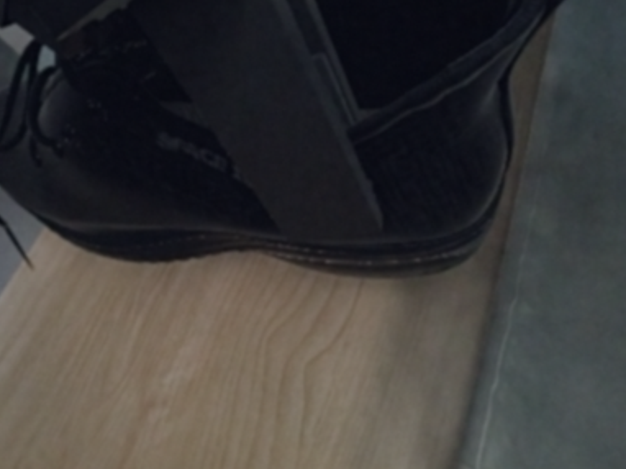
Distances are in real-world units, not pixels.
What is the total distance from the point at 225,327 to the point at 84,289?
4.14 inches

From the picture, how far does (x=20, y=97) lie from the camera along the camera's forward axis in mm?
143

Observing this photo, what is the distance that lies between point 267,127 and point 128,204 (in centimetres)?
7.9

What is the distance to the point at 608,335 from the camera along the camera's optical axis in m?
0.194

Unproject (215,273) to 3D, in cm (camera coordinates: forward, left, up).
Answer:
(22.0, 6.5, -2.2)

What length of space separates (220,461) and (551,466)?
146mm

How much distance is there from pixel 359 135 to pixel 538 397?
6.32 inches

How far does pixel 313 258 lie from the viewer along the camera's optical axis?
0.152 metres

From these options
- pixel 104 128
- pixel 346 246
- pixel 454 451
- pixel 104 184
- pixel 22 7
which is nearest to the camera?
pixel 22 7

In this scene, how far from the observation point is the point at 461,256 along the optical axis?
16.1cm

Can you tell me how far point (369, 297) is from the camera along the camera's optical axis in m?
0.210

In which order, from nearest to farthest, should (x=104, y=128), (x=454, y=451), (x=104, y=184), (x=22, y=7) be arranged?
(x=22, y=7) → (x=104, y=128) → (x=104, y=184) → (x=454, y=451)

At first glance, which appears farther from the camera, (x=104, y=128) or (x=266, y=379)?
(x=266, y=379)

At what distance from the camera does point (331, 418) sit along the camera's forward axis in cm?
19.7

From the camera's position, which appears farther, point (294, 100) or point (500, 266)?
point (500, 266)

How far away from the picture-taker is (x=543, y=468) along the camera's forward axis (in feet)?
0.598

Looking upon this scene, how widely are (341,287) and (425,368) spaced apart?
0.177 feet

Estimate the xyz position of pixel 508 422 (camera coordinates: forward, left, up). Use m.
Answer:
(0.185, -0.080, -0.077)

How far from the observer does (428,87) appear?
7.2cm

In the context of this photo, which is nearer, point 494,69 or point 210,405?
point 494,69

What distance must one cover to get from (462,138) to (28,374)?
274mm

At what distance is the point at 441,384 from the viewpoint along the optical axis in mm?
198

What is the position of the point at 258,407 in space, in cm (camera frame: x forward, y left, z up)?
(20.0, 3.3, -8.8)
